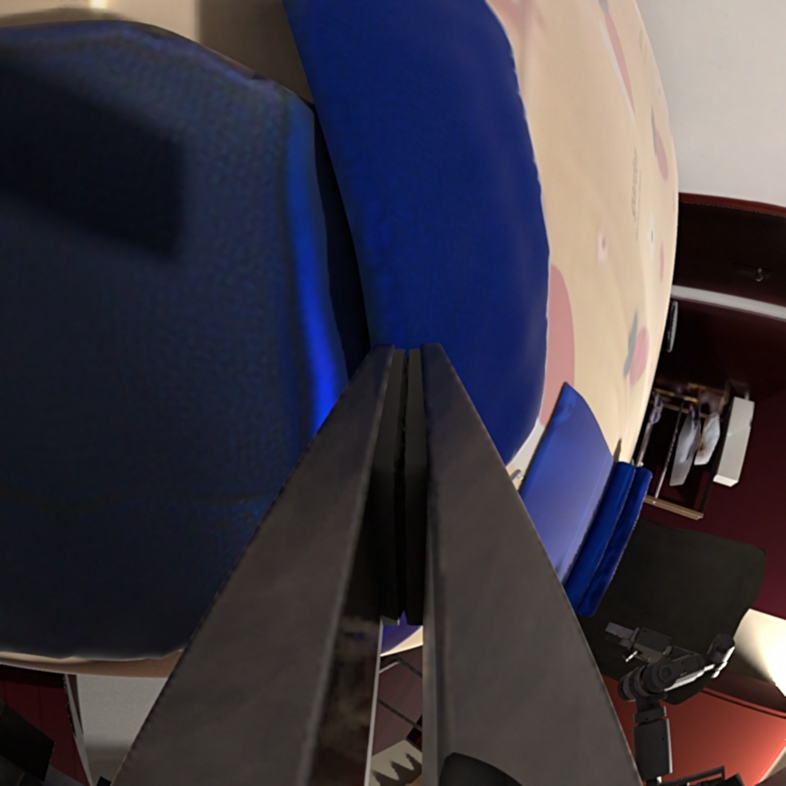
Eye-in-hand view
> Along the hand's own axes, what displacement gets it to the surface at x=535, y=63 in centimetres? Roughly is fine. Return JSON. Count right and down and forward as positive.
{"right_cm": 10, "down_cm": -20, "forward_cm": 23}
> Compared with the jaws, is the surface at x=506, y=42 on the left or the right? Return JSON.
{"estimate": "right"}
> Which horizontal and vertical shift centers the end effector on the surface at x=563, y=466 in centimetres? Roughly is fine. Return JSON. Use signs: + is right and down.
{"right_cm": 17, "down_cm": 19}
